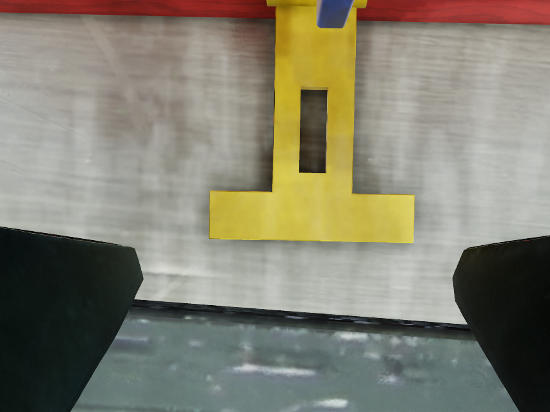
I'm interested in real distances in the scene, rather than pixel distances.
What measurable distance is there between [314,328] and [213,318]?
4.3 centimetres

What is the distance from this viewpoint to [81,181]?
150 millimetres

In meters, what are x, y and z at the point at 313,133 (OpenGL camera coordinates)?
(0.016, 0.030, -0.145)

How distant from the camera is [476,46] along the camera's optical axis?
0.141 metres

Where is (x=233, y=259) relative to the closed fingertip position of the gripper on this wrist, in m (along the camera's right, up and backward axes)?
(-0.022, -0.013, -0.057)

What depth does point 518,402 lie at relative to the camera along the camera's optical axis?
0.226ft

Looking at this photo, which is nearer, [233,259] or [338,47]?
[338,47]

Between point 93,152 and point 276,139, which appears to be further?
point 93,152

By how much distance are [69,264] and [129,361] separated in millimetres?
100

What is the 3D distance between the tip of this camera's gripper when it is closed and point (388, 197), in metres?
0.048

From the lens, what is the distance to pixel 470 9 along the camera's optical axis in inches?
5.05

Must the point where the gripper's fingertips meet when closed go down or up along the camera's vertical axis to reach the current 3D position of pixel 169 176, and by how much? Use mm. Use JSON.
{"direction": "up", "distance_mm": 21}

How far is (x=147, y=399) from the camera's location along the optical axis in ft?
0.505

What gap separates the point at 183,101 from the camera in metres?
0.147

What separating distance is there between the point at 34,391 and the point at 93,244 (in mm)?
29

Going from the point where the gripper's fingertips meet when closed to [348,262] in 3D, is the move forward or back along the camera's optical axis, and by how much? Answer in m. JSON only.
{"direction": "forward", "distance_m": 0.055}

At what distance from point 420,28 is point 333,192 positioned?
7.8cm

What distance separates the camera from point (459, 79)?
14.2 cm

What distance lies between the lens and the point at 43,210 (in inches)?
5.98

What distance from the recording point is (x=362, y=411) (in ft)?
0.494

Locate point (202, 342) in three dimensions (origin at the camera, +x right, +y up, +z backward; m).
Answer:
(-0.030, -0.057, -0.151)

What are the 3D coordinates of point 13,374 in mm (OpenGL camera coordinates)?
(-41, -27, -58)

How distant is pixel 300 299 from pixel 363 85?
0.092 meters

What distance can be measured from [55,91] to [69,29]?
0.083ft

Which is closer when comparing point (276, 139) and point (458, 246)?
point (276, 139)
